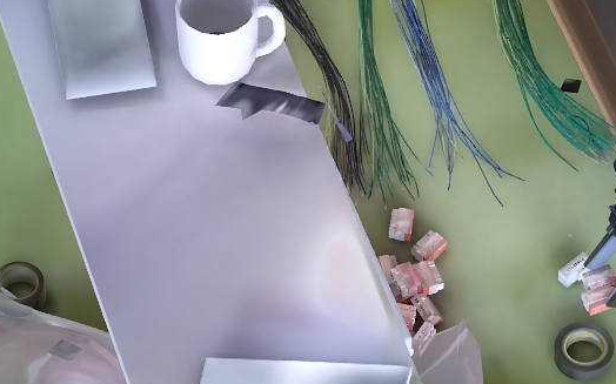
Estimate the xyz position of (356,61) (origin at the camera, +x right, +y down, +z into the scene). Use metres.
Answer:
(0.050, -0.135, 4.261)

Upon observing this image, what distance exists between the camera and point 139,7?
3.82 m

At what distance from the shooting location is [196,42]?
12.273ft

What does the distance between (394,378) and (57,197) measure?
678mm

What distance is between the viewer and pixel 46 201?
416.5 cm

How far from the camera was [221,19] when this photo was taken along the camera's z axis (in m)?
3.82

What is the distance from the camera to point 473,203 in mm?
4155

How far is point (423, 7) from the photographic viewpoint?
429.8cm

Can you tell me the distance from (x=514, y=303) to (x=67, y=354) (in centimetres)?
45.8

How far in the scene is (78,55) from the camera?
378.6 centimetres

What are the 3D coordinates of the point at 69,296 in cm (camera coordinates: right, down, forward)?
(-23.6, 10.4, 409.8)

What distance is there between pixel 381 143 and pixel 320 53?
5.21 inches

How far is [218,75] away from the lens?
3.77 m
